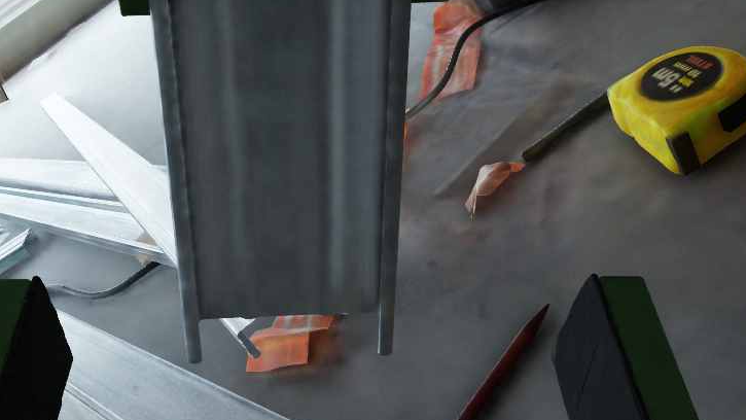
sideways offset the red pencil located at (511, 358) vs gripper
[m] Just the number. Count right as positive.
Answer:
0.095
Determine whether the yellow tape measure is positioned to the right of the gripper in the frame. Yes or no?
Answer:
yes
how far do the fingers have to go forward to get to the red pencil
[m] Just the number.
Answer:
0.101
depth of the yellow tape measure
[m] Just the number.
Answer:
0.403
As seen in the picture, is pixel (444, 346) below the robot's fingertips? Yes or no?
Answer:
yes
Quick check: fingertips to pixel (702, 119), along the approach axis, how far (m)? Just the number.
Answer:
0.200
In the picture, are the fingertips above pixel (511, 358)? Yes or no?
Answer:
yes
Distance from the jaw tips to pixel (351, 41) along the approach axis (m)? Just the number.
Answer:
0.044
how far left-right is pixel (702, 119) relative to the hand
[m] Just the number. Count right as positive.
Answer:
0.201
